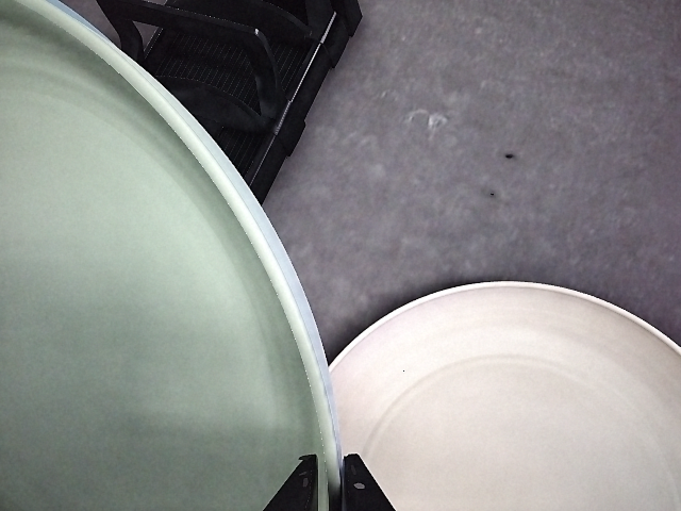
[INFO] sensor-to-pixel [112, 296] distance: 0.179 m
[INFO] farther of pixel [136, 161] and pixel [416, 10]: pixel [416, 10]
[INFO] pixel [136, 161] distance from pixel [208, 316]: 0.039 m
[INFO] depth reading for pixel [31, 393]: 0.208 m
